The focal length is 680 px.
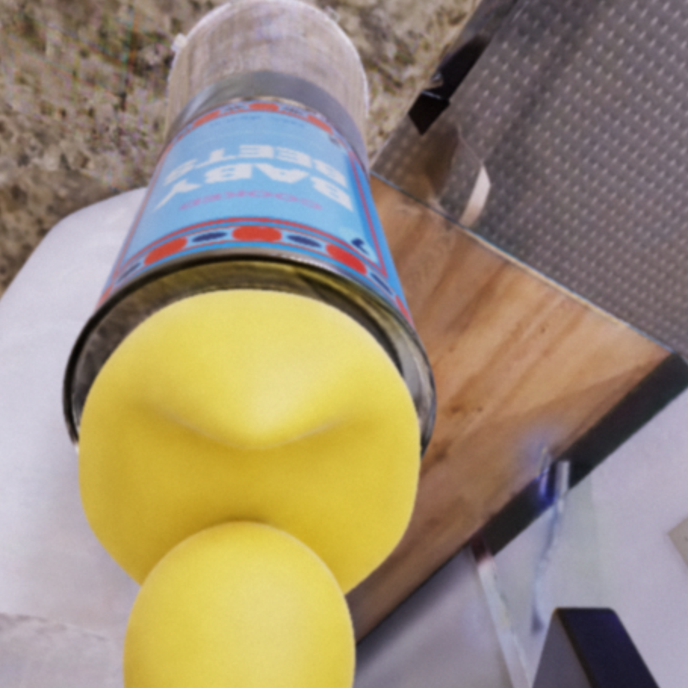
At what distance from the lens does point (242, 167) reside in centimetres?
15.6

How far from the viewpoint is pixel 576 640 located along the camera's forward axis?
8.1 cm

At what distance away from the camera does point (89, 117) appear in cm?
35.8

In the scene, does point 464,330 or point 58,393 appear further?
point 464,330

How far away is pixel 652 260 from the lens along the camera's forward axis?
1.54 m

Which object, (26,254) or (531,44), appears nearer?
(26,254)

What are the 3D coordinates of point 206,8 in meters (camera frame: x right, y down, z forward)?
(-0.069, -0.167, 0.337)

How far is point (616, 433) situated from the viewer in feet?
5.68

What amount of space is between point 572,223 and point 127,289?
57.83 inches

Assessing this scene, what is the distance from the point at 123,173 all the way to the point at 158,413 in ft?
1.03

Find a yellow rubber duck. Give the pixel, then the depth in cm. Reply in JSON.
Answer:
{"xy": [285, 466], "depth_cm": 10.6}

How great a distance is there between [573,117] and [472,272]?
36.1 centimetres

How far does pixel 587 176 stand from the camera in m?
1.42

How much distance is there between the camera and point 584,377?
1.72 meters

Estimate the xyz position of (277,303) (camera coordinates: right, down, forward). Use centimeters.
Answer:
(-1.0, -0.6, 10.4)

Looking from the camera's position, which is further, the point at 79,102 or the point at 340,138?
the point at 79,102

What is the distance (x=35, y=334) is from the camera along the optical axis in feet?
0.81

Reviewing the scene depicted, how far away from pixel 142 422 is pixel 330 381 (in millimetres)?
31
